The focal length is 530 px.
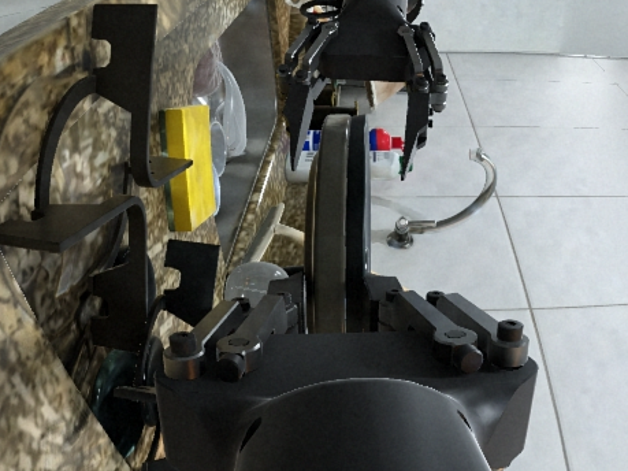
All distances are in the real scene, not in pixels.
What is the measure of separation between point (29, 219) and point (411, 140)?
22.5cm

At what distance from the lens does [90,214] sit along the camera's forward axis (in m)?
0.250

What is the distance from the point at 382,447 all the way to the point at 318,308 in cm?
13.4

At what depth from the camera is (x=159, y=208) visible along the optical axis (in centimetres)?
46.7

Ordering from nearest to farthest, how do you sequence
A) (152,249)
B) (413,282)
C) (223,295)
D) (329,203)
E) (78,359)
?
(329,203), (78,359), (152,249), (223,295), (413,282)

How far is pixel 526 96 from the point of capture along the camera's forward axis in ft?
4.868

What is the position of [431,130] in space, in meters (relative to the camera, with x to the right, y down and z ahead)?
(0.308, -0.270, 1.344)

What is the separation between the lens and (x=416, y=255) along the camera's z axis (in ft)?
3.176

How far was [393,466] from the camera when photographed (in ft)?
0.221

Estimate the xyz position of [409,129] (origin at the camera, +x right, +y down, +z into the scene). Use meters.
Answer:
(0.056, -0.061, 0.300)

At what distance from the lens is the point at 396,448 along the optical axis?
72 millimetres

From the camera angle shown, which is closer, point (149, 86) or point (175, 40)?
point (149, 86)

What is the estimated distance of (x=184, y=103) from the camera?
1.708 feet

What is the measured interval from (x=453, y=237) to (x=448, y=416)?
0.945m

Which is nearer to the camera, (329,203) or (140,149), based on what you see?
(329,203)

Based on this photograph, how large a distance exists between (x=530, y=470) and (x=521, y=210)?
1.925 feet

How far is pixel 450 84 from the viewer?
5.175 ft
